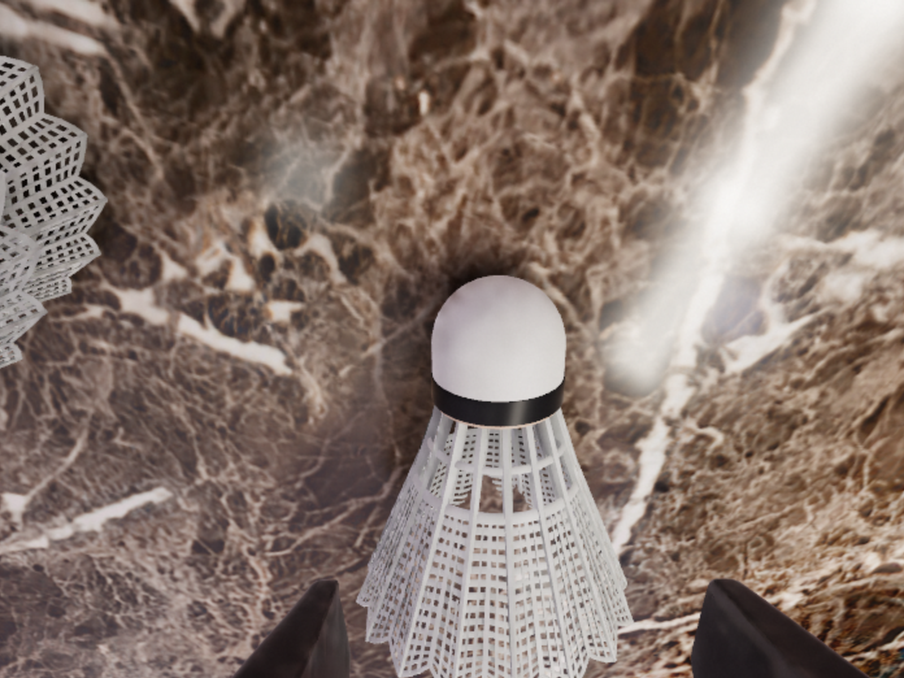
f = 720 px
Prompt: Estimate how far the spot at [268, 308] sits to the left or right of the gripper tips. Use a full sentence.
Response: The left/right displacement of the spot at [268, 308] relative to the tool tip is 0.047 meters to the left.

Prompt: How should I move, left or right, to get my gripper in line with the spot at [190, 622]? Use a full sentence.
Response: To center on the spot at [190, 622], the arm must translate left.

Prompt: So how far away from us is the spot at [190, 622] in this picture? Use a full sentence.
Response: The camera is separated from the spot at [190, 622] by 0.223 meters.

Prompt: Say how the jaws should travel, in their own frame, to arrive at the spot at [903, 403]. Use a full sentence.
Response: The hand-frame displacement from the fingertips to the spot at [903, 403] is 0.098 meters to the right, 0.019 meters down and 0.084 meters forward.

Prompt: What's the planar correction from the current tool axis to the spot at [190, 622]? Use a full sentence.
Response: To line the gripper up with the spot at [190, 622] in its own frame, it should move 0.089 meters to the left and 0.107 meters down.

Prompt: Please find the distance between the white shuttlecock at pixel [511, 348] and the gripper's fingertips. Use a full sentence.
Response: The gap from the gripper tips to the white shuttlecock at pixel [511, 348] is around 0.055 meters.

